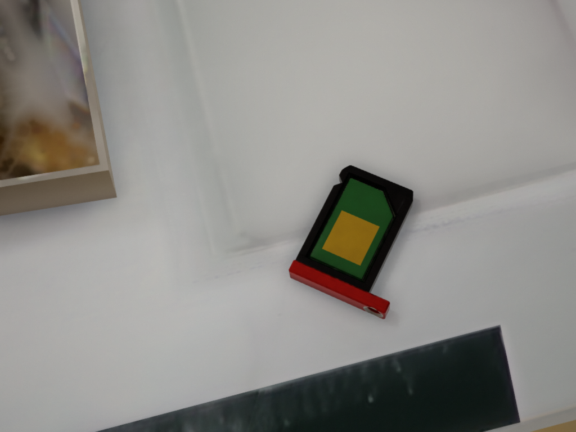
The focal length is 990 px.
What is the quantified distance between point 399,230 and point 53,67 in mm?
111

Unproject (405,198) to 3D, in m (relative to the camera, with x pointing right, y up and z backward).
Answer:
(0.031, 0.005, -0.262)

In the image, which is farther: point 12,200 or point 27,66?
point 27,66

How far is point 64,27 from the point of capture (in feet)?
0.960

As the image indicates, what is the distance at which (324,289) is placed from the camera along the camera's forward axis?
0.255 metres

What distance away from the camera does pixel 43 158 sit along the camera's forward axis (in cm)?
27.6

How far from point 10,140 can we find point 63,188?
3.0cm

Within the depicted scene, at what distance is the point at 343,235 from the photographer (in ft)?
0.852

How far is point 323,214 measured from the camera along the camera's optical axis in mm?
262

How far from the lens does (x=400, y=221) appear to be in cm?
26.0

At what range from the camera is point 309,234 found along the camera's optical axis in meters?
0.260

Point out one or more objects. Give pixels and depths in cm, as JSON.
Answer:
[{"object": "sim card", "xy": [354, 218], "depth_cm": 26.1}]

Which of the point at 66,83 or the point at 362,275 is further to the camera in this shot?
the point at 66,83

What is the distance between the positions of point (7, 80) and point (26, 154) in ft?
0.083

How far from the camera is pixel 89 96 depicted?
0.860ft

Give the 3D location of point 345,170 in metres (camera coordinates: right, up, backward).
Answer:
(0.015, 0.012, -0.267)

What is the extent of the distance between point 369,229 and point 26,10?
4.88 inches
